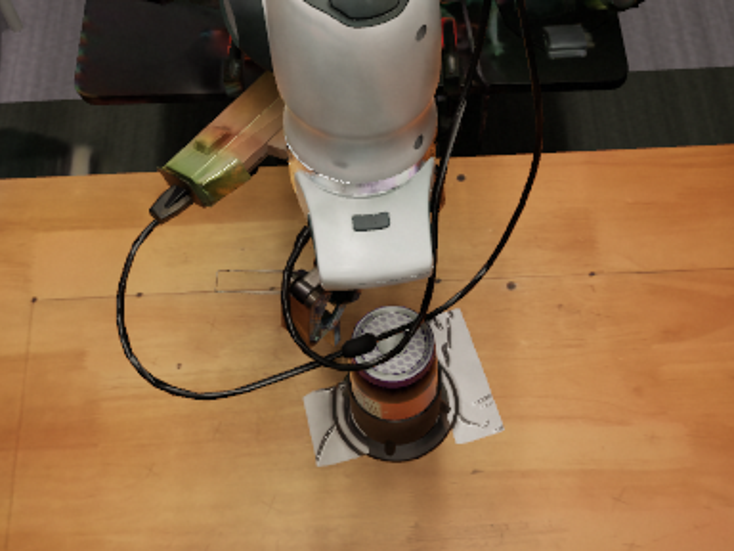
Please tell me the depth of the black jar holder at x=339, y=437 as seen from the camera. In m, please.
Somewhere near 0.873 m.

Please tell me the depth of the point at x=228, y=511 as seen from the camera. In m, please.
Somewhere near 0.846 m.

Please tell me the depth of the point at x=610, y=159 as seen from the camera. In m, please.
Somewhere near 1.003 m.

